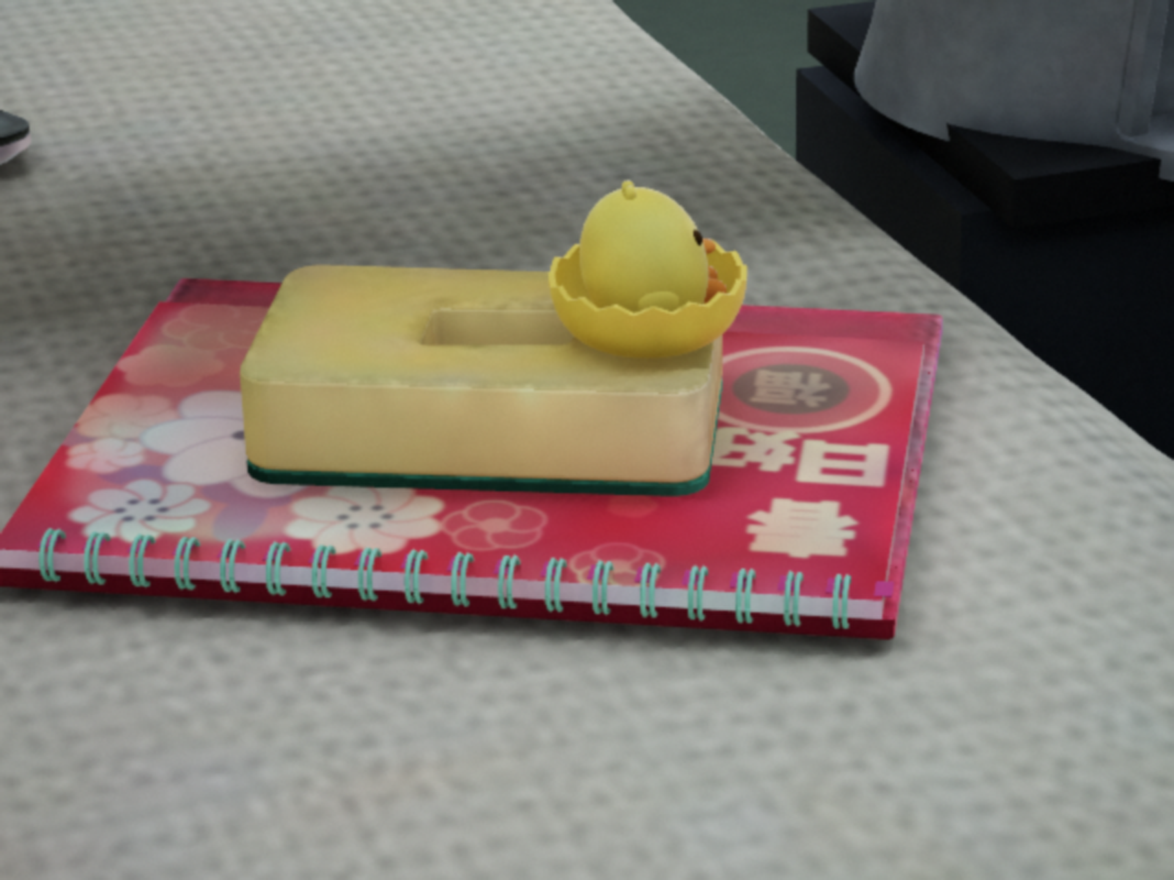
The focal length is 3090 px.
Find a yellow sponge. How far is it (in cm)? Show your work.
Pixel: (459, 374)
Endpoints: (240, 372), (722, 387)
Span in the image = √((722 − 240)² + (387 − 372)²) = 482 px
True span ≈ 11.4 cm
Distance = focal length × true span ÷ span in the image = 3090 × 11.4 ÷ 482 = 73.1 cm
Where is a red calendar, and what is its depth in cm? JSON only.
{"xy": [820, 541], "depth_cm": 70.8}
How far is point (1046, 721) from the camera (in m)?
0.66
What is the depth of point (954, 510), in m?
0.75
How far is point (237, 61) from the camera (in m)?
1.06
